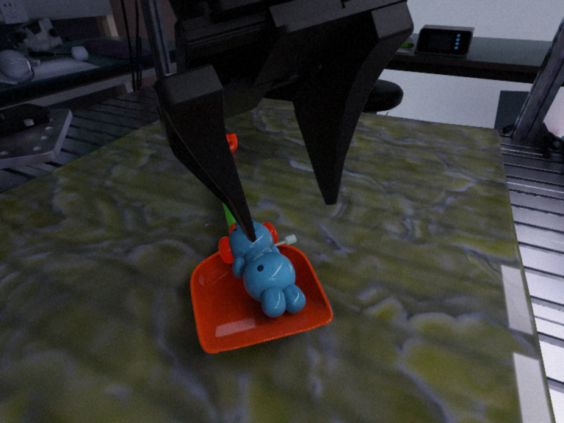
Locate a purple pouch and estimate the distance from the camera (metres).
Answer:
[111, 50], 1.211 metres

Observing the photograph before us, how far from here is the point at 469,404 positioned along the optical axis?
0.212 meters

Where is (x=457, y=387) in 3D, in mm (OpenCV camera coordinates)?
(120, 120, 221)

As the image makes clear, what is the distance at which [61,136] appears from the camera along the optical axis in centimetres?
55.1

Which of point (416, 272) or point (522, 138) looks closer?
point (416, 272)

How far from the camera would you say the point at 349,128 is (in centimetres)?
18.0

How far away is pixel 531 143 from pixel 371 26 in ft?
1.878

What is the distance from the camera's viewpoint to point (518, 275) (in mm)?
305

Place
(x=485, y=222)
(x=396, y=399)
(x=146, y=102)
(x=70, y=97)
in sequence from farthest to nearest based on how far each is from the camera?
(x=70, y=97)
(x=146, y=102)
(x=485, y=222)
(x=396, y=399)

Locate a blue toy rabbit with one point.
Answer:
(279, 289)

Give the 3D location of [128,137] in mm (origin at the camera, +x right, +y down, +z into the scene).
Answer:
(-270, -130, 569)

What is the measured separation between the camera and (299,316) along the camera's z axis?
22.9cm

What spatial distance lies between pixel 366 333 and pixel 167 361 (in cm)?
15.3

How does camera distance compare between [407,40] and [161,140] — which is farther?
[407,40]

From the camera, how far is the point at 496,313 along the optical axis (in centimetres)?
27.0

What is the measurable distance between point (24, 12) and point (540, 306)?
5.785ft

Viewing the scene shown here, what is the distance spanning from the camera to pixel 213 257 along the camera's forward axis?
29.0 centimetres

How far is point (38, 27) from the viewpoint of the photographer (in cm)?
125.1

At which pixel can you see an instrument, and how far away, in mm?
(446, 45), 1140 mm

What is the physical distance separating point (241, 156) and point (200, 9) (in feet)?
1.289
